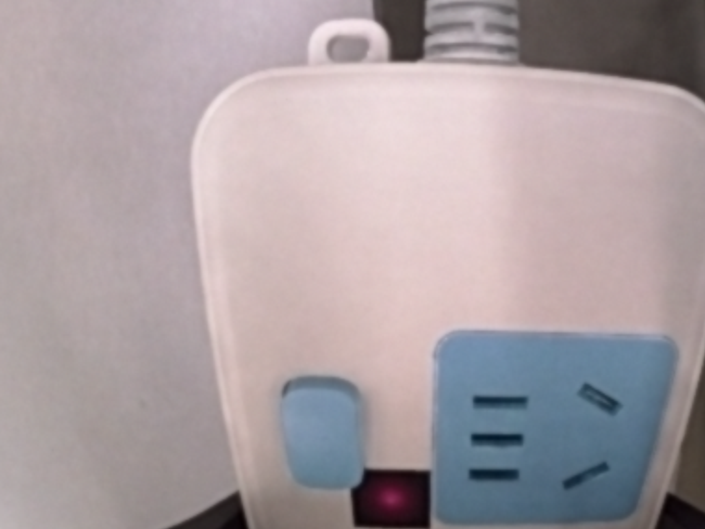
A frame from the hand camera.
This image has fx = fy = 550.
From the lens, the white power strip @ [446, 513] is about 7.7 centimetres away.
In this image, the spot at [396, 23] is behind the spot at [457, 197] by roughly 13.6 centimetres.
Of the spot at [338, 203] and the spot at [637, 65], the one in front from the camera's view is the spot at [338, 203].
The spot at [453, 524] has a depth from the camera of 7.8 centimetres.
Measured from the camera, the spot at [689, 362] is 6.5 centimetres away.
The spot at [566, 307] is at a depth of 6.6 centimetres.
